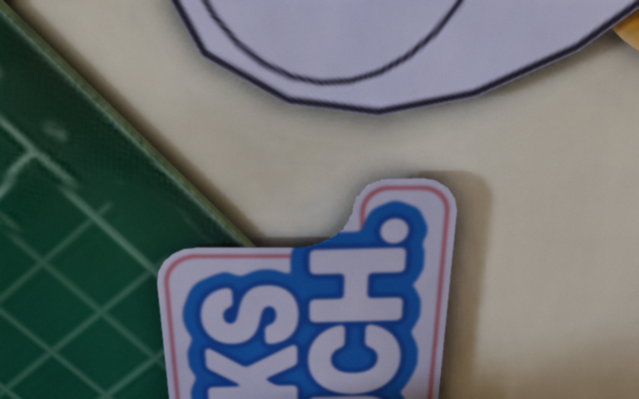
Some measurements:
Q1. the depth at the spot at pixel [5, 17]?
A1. 0.079m

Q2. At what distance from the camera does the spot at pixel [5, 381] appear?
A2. 0.100m

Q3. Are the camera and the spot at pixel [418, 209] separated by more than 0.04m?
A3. yes

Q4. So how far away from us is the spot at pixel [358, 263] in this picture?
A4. 0.090m

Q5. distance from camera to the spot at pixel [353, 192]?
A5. 0.091m

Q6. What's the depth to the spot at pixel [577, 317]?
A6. 0.099m

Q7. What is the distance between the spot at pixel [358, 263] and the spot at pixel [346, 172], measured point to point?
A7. 0.012m

